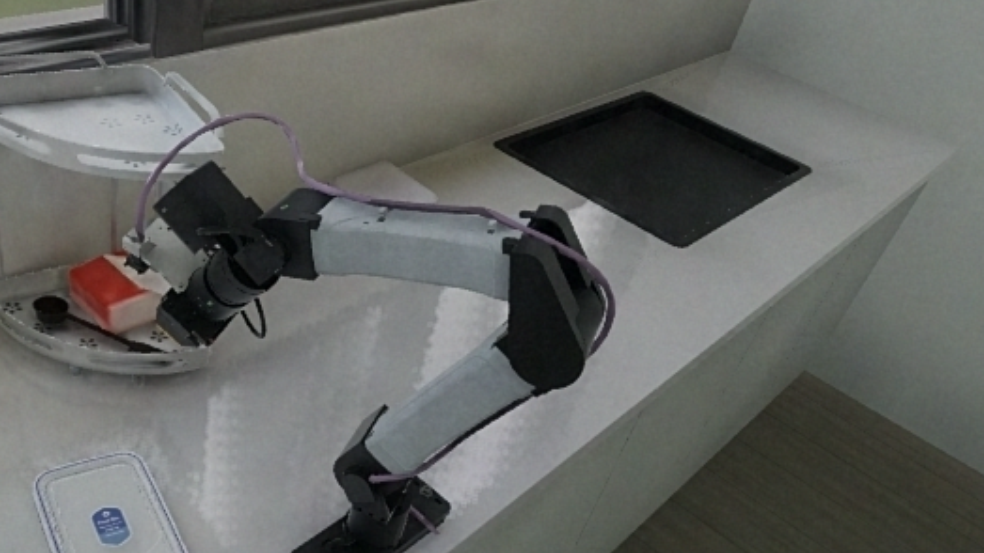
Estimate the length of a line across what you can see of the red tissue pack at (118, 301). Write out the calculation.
Actual size: about 12.2 cm
Edge pixels: (71, 269), (148, 322)
Size in pixels = sqrt((148 - 71)^2 + (322 - 269)^2) = 93 px
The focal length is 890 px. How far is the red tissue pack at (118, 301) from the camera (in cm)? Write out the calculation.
Depth = focal length * actual size / size in pixels = 890 * 12.2 / 93 = 116.8 cm
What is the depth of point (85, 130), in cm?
101.0
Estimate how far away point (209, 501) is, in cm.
100.5
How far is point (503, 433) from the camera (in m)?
1.175
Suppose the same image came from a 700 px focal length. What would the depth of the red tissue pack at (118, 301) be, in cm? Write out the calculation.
Depth = focal length * actual size / size in pixels = 700 * 12.2 / 93 = 91.8 cm
